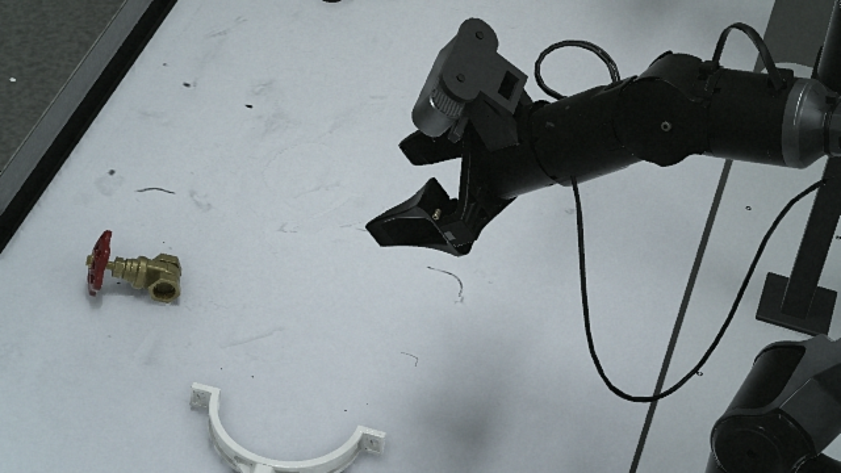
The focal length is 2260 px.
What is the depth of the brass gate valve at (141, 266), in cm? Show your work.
True size ~ 7.4 cm
Edge pixels: (85, 262), (181, 270)
Size in pixels = sqrt((181 - 85)**2 + (270 - 262)**2) = 96 px
Distance from the camera = focal length * true size / size in pixels = 2260 * 7.4 / 96 = 174.2 cm
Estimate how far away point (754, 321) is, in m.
1.832
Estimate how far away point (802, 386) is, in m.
1.485
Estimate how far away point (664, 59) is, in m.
1.452
